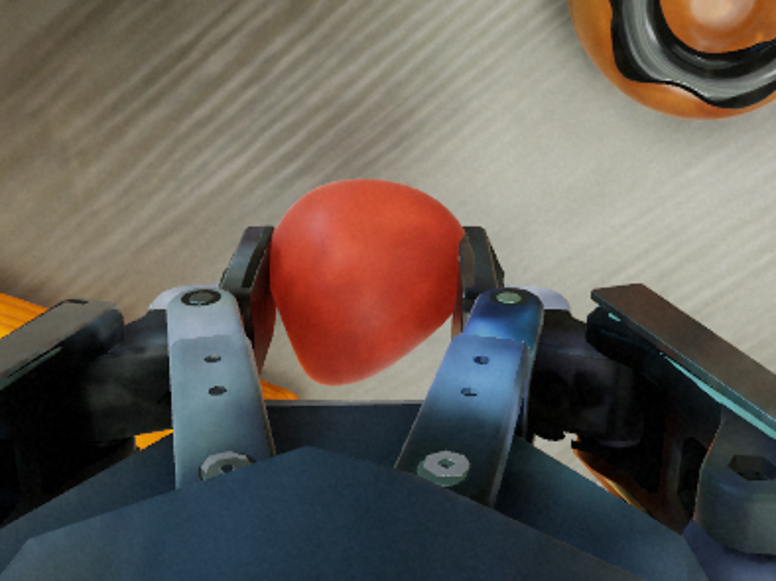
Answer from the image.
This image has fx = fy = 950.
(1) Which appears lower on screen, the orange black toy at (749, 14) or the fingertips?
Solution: The fingertips
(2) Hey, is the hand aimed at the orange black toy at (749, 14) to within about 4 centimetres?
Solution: No
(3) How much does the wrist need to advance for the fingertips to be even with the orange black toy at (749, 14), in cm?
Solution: 1.9 centimetres
